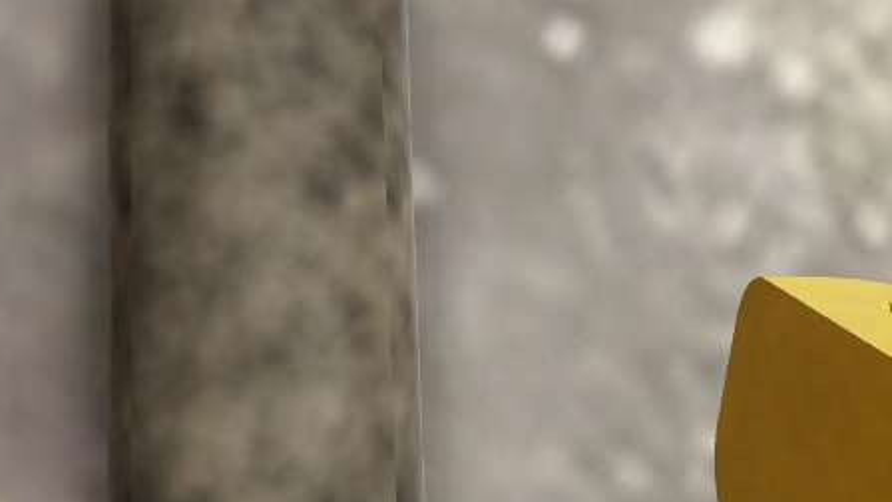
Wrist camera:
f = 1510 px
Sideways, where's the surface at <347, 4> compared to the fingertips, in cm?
Right 1.0 cm

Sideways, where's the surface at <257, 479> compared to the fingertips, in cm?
Right 0.3 cm

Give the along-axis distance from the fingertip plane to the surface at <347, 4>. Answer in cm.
3.8 cm

